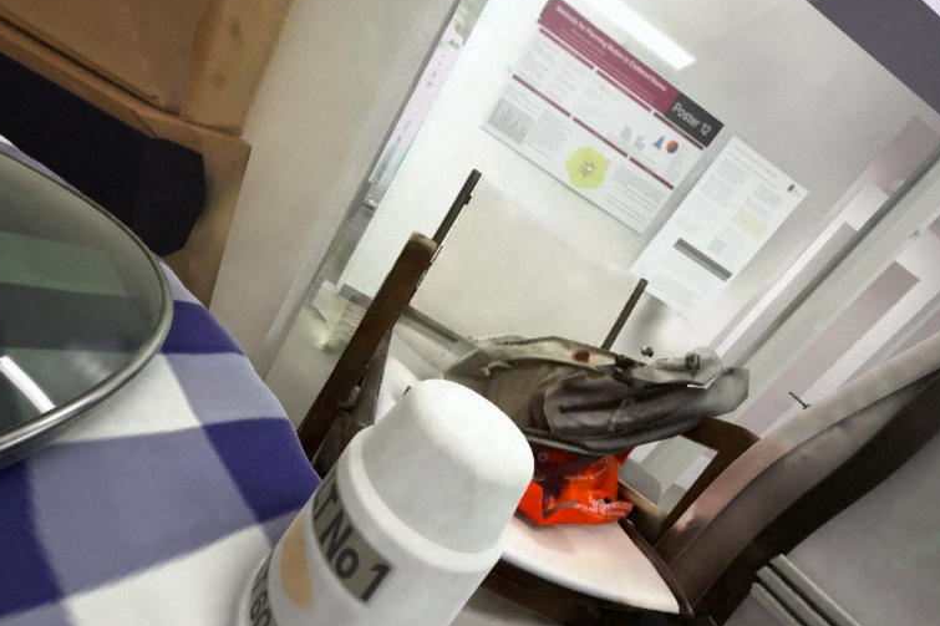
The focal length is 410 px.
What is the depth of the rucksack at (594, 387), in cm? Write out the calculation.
True span ≈ 16.3 cm
Edges: (591, 455), (597, 347)
Span in the image = √((597 - 591)² + (455 - 347)²) = 108 px
Distance = focal length · true span / span in the image = 410 · 16.3 / 108 = 61.9 cm
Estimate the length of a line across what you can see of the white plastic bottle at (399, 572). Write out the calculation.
True span ≈ 3.6 cm
Edges: (305, 504), (457, 613)
Span in the image = √((457 - 305)² + (613 - 504)²) = 187 px
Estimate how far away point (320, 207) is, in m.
0.919
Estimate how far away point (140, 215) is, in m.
0.452
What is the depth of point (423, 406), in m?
0.074
